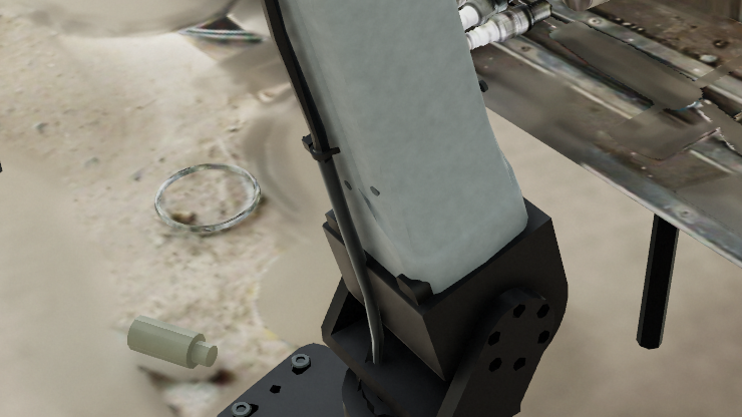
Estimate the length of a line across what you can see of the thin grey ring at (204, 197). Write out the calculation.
True size ≈ 8.5 cm
Edges: (155, 197), (259, 197)
Size in pixels = 259 - 155 = 104 px
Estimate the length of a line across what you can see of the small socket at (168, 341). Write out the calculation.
True size ≈ 6.6 cm
Edges: (129, 329), (216, 357)
Size in pixels = sqrt((216 - 129)^2 + (357 - 329)^2) = 91 px
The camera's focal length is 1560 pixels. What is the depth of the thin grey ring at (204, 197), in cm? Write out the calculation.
Depth = focal length * true size / size in pixels = 1560 * 8.5 / 104 = 127.5 cm
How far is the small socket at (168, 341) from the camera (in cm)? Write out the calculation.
Depth = focal length * true size / size in pixels = 1560 * 6.6 / 91 = 113.1 cm
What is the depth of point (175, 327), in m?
1.102
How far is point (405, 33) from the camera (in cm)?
50.7
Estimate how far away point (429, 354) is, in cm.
58.2
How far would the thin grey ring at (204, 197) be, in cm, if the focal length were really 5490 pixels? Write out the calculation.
Depth = focal length * true size / size in pixels = 5490 * 8.5 / 104 = 448.7 cm
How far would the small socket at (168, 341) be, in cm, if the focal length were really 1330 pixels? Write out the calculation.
Depth = focal length * true size / size in pixels = 1330 * 6.6 / 91 = 96.5 cm
